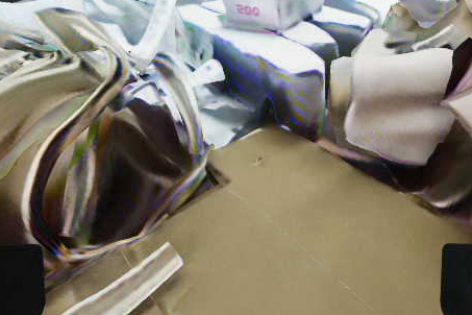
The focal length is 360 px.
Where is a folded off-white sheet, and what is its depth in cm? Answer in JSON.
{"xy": [413, 83], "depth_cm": 29.1}
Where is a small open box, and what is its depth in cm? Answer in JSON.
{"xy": [246, 0], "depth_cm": 43.3}
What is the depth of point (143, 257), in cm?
25.0
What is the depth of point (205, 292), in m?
0.228
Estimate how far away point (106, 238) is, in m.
0.275
